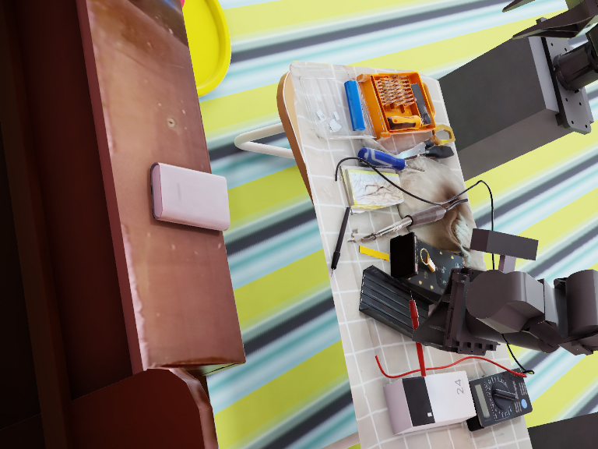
Q1. Checking: how far is the white rectangular box at 444,404 from my camera right now?
A) 4.67 metres
B) 1.28 metres
C) 2.44 metres
A1. B) 1.28 metres

Q2. Checking: how far is the soldering iron at 410,218 from my camera right now?
A) 1.37 metres
B) 0.65 metres
A2. A) 1.37 metres

Q3. Checking: how far is the power bank at 189,207 from my camera right now?
A) 0.51 metres
B) 1.10 metres
C) 0.23 metres
A3. B) 1.10 metres

Q4. Checking: how far is the point at 190,32 from my camera right now?
A) 1.53 metres
B) 2.41 metres
C) 0.97 metres
A4. A) 1.53 metres

Q5. Checking: how far is the point at 522,189 from my camera right now?
A) 3.15 metres
B) 2.04 metres
A5. B) 2.04 metres

Q6. Checking: how far is the point at 290,447 from my camera right now?
A) 0.79 metres
B) 0.45 metres
C) 1.40 metres
A6. C) 1.40 metres

Q7. Estimate the distance that separates the soldering iron at 410,218 and the point at 436,404.
A) 0.54 metres
B) 0.12 metres
C) 0.26 metres
A7. C) 0.26 metres

